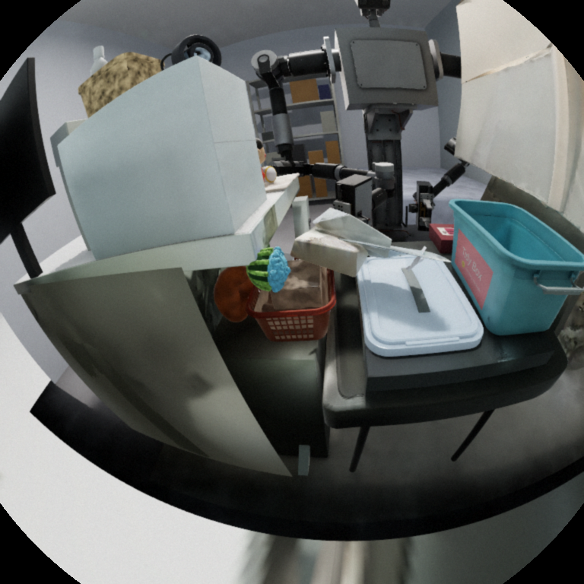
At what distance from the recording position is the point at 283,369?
411mm

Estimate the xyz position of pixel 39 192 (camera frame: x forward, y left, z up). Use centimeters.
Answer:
(22.8, 40.8, 16.2)

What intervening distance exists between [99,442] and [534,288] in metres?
1.472

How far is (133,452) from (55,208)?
5.230 feet

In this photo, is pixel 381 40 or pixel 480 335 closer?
pixel 480 335

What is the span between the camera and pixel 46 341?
1012 millimetres

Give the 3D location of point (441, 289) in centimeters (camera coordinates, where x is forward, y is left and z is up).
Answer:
(38.7, -26.6, 0.5)

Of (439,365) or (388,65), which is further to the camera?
(388,65)

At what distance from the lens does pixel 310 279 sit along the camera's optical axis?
407mm

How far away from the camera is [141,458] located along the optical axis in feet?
2.259

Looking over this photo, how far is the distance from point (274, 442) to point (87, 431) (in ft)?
3.195

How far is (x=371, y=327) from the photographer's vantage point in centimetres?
35.0

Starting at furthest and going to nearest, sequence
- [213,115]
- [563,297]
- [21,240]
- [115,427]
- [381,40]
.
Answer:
[115,427] → [381,40] → [21,240] → [563,297] → [213,115]

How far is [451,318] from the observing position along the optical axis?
32.9 centimetres

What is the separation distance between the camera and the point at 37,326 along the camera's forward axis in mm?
960

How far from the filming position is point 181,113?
0.550 ft

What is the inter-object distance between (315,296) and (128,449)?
1.009 metres
